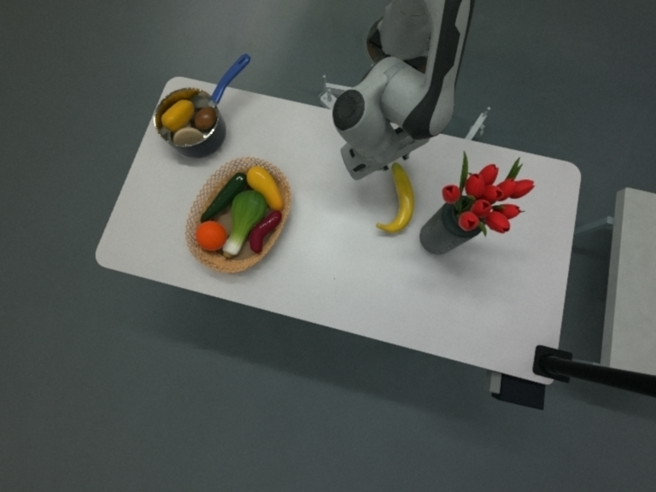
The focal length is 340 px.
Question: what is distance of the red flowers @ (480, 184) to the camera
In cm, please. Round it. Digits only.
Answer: 60

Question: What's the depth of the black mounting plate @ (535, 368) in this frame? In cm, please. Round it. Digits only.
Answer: 81

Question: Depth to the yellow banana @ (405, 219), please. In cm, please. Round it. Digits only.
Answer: 87

